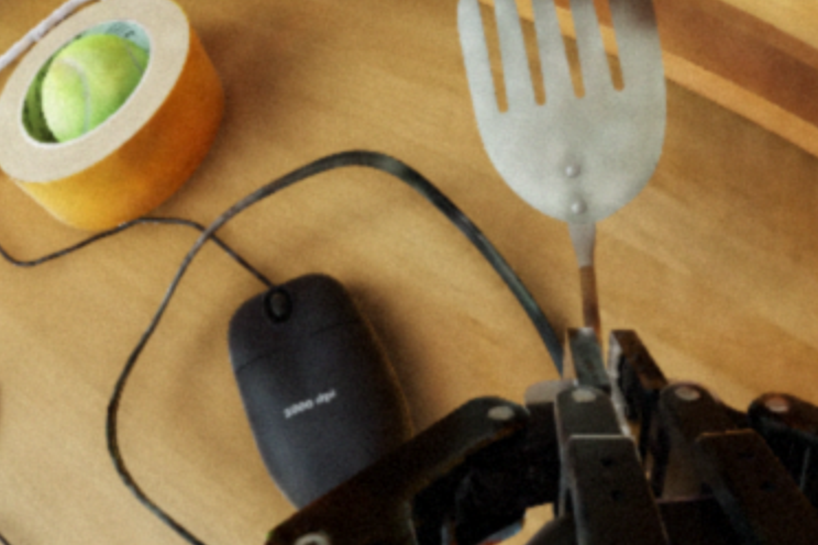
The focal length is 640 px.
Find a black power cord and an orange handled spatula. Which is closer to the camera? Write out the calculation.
Black power cord: pixel (412, 179), depth ≈ 25.1 cm
Orange handled spatula: pixel (581, 157), depth ≈ 18.6 cm
Comparison: 18.6 < 25.1
Answer: orange handled spatula
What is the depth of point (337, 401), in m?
0.22
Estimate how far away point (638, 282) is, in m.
0.27
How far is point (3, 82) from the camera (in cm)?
31.3
